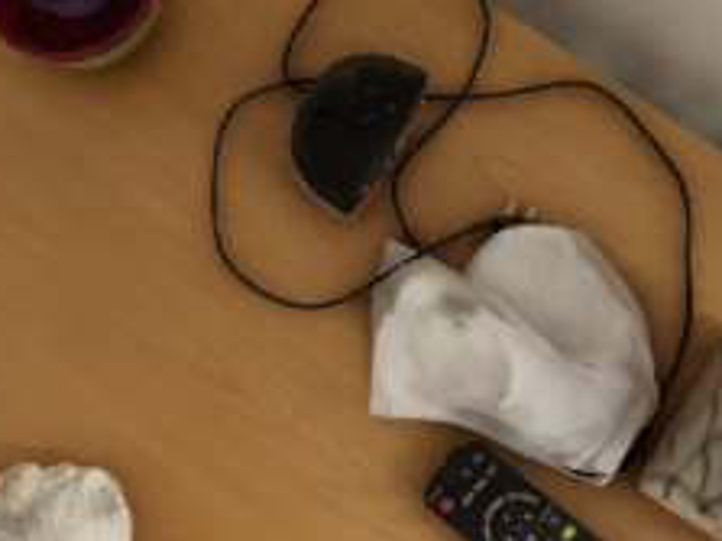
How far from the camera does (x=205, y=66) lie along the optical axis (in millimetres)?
618

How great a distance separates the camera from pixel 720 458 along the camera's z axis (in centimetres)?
51.3

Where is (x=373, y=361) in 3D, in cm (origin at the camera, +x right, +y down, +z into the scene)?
(0.7, 5.5, 60.2)

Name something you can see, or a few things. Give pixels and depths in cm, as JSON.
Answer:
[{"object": "black remote control", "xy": [493, 494], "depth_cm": 57.5}, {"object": "crumpled white paper towel", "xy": [564, 383], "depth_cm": 55.8}]

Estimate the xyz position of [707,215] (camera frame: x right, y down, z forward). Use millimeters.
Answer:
(209, -34, 618)

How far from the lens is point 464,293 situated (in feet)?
1.833

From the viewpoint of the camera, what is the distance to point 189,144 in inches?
24.16

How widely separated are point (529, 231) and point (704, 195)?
120 mm

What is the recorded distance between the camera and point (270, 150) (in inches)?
24.20

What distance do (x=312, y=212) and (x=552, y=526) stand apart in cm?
23.4

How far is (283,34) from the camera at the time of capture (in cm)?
62.1

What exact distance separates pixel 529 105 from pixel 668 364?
0.588 ft

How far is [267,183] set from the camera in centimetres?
61.3

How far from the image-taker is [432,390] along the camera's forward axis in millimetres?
578
